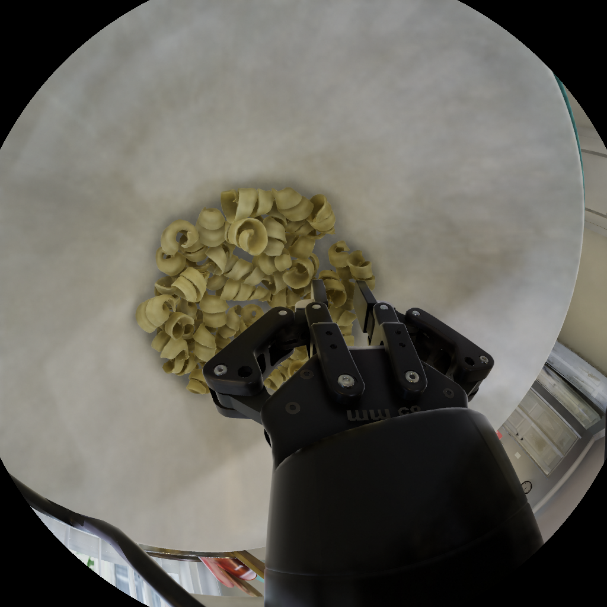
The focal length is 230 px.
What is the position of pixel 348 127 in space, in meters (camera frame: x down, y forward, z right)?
(-0.074, 0.077, 0.019)

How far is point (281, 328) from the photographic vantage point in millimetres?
115

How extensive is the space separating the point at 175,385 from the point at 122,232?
12.5cm

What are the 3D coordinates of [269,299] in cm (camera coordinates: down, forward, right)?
(-0.3, 17.7, -2.6)

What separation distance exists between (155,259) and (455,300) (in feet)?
0.65

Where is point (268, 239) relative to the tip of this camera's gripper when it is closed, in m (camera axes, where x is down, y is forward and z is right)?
(-0.031, -0.029, -0.047)

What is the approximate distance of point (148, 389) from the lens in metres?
0.14

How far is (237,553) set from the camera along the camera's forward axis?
15.2 centimetres

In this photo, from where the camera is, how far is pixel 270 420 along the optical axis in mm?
69

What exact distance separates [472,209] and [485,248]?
0.077ft

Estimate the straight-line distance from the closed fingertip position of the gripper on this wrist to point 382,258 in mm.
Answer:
42

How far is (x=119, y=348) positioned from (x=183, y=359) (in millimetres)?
49

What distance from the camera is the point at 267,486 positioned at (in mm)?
155

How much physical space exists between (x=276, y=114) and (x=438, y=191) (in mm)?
82

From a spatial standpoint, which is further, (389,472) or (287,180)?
(287,180)

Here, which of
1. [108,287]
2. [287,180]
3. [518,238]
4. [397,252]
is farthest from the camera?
[397,252]

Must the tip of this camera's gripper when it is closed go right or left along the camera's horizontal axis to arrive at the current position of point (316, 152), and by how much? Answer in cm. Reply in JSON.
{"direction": "left", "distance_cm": 1.9}

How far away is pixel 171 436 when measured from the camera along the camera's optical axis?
0.14 meters

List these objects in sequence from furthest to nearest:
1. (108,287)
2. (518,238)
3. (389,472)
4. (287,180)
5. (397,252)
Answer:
(397,252), (287,180), (108,287), (518,238), (389,472)

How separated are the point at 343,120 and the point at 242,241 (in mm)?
82

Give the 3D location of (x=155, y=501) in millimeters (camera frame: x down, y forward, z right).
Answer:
(133, 95, -100)

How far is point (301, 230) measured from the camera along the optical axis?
0.499ft

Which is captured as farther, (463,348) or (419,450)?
(463,348)

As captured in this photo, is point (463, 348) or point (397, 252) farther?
point (397, 252)

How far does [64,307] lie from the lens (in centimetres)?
6.7

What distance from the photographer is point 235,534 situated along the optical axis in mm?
112

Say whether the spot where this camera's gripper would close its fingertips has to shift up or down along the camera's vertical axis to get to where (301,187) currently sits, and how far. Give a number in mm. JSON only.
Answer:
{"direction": "up", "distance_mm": 63}
